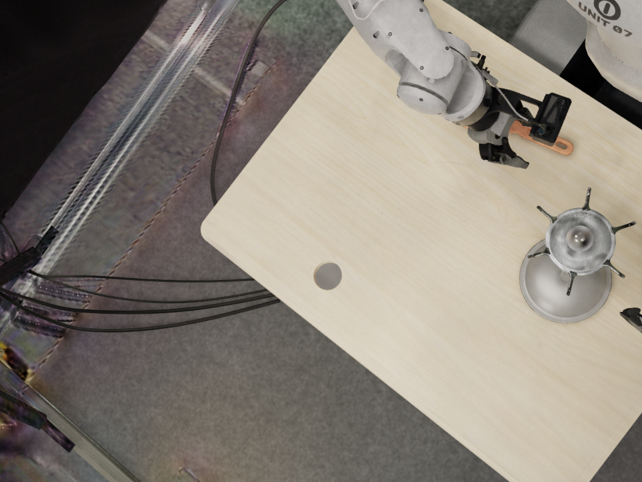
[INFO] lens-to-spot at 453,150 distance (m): 1.6
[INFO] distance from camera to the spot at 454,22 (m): 1.7
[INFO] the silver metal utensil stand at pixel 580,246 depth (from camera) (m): 1.1
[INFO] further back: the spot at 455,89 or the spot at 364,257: spot at 364,257
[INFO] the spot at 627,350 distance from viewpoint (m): 1.5
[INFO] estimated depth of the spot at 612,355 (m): 1.5
